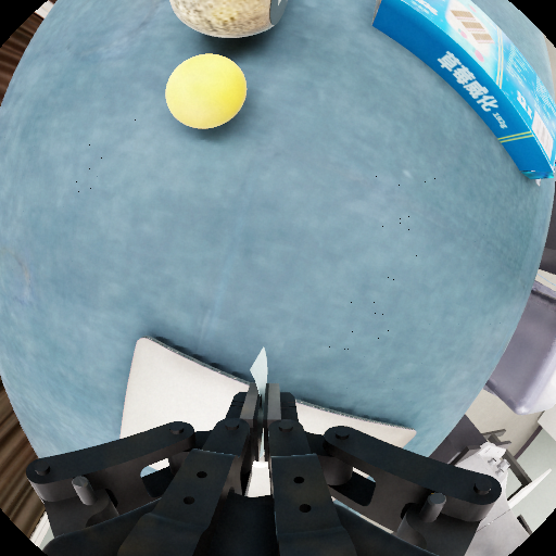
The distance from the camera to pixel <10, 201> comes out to 14.7 cm.
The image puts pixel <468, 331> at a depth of 19.5 cm.
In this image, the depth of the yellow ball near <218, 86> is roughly 10.1 cm.
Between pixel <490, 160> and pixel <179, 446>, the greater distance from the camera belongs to pixel <490, 160>.
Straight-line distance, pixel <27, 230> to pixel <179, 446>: 26.3 cm.
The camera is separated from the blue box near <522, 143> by 12.1 cm.
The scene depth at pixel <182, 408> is 19.0 cm.
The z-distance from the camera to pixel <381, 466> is 5.0 cm.
